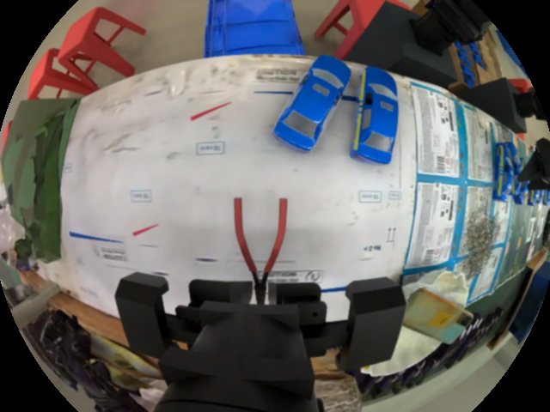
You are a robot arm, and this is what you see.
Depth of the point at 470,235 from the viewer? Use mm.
235 mm
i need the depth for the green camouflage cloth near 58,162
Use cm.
20.3 cm
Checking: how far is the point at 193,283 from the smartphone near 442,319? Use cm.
38.6 cm
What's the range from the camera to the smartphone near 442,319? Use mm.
211 mm
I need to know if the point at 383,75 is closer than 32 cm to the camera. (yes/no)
yes
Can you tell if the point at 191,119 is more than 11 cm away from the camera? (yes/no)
yes
